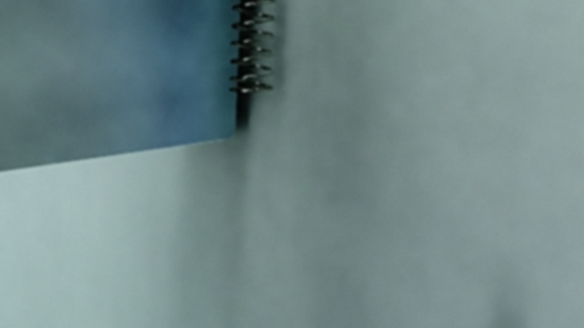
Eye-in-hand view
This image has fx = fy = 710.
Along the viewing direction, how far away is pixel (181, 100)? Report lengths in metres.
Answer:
0.23 metres
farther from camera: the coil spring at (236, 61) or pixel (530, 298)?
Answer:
The coil spring at (236, 61)
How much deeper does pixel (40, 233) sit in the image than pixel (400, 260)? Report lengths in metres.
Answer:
0.15 metres
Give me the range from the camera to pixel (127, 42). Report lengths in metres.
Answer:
0.21 metres
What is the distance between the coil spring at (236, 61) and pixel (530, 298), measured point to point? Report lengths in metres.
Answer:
0.11 metres
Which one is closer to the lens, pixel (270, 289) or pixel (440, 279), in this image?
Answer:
Pixel (440, 279)
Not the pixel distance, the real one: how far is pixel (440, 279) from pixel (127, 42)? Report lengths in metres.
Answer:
0.12 metres
